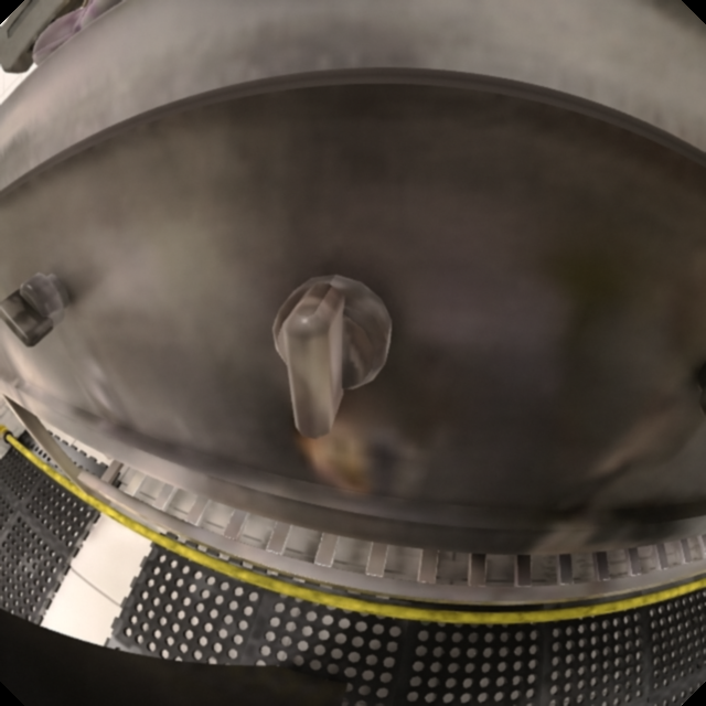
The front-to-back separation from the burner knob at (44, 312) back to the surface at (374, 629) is thirty-seven centimetres.
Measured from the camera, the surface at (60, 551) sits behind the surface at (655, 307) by forty-four centimetres.
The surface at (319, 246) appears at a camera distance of ten centimetres.
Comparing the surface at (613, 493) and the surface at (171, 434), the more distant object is the surface at (171, 434).
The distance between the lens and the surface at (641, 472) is thirteen centimetres.
